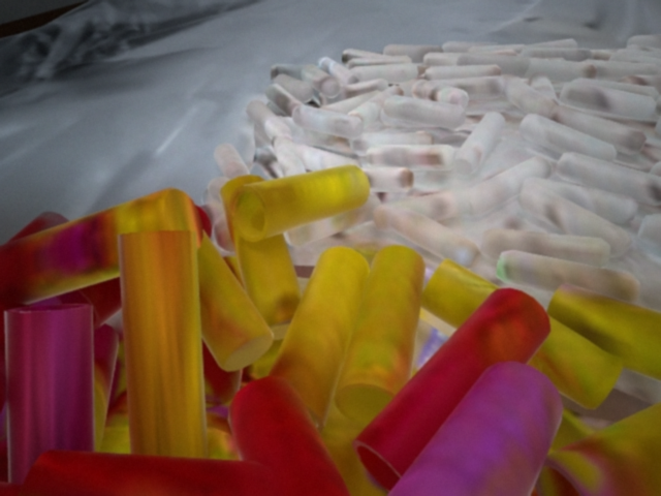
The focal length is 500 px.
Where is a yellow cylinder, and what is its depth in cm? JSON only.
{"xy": [395, 300], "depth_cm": 11.1}
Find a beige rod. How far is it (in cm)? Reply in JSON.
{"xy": [315, 79], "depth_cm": 22.7}
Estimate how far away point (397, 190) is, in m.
0.168
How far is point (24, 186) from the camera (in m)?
0.189
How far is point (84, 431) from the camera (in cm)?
9.2
